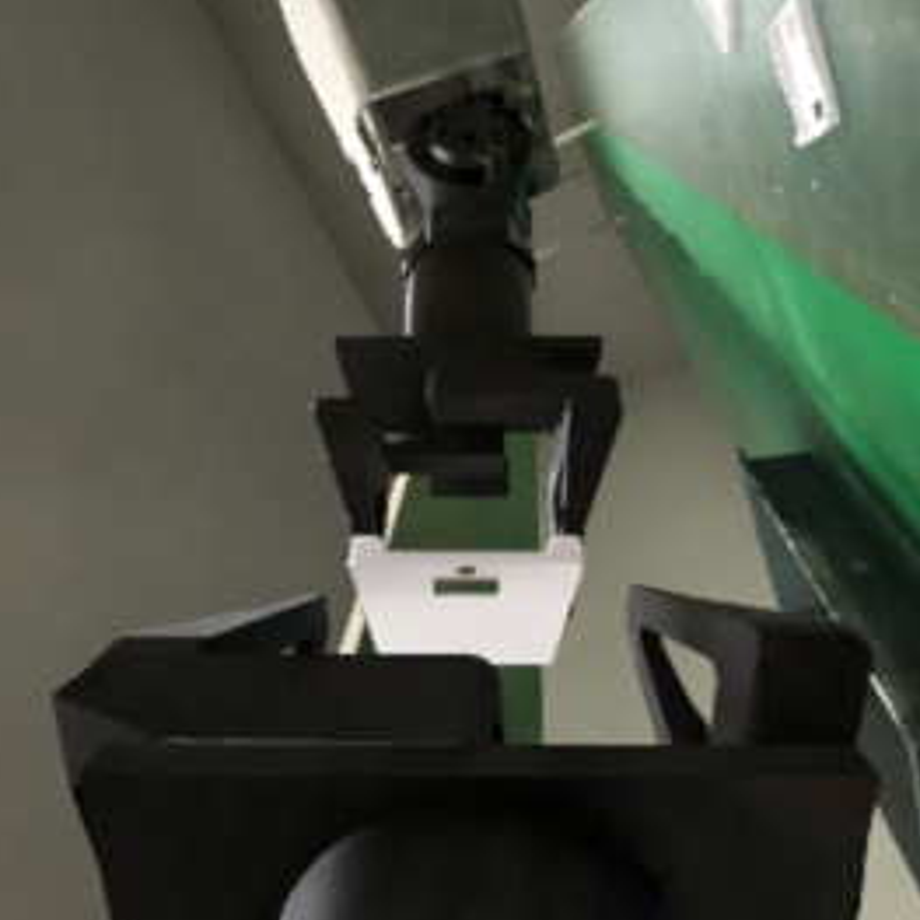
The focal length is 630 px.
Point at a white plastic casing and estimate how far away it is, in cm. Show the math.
Pixel: (439, 620)
Edges: (361, 599), (572, 599)
Span in pixels = 572 - 361 = 211 px
Actual span ~ 6.6 cm
Distance = focal length * actual span / span in pixels = 630 * 6.6 / 211 = 19.7 cm
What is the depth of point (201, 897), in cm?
8.6
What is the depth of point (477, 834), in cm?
7.6
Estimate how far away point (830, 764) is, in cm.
8.2
